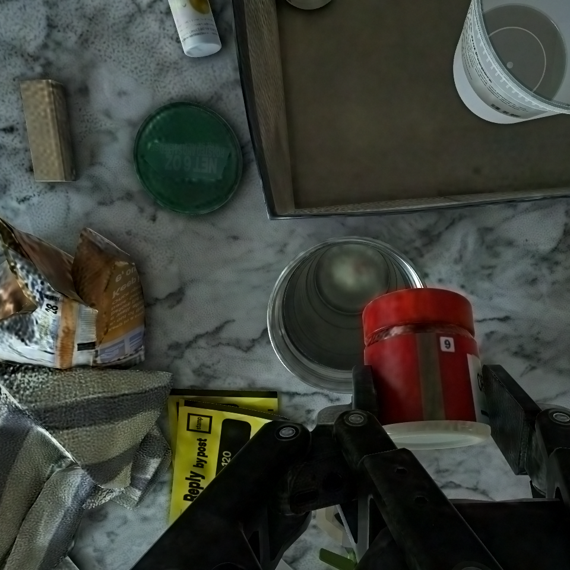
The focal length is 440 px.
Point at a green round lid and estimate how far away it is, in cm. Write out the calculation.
Pixel: (204, 169)
Edges: (187, 102), (187, 214)
Size in the image = 214 - 102 = 112 px
Physical size: about 8.8 cm
Depth = focal length * physical size / size in the image = 440 * 8.8 / 112 = 34.6 cm
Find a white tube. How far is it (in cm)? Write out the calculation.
Pixel: (202, 26)
Edges: (177, 31), (213, 19)
Size in the image = sqrt((213 - 177)^2 + (31 - 19)^2) = 38 px
Physical size: about 2.7 cm
Depth = focal length * physical size / size in the image = 440 * 2.7 / 38 = 31.3 cm
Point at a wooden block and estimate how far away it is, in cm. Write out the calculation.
Pixel: (46, 143)
Edges: (40, 79), (55, 181)
Size in the image = sqrt((55 - 40)^2 + (181 - 79)^2) = 103 px
Physical size: about 7.6 cm
Depth = focal length * physical size / size in the image = 440 * 7.6 / 103 = 32.5 cm
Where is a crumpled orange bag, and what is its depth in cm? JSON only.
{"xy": [9, 313], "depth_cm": 35.3}
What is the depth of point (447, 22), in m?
0.334
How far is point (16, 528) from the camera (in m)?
0.395
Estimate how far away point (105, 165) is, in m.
0.365
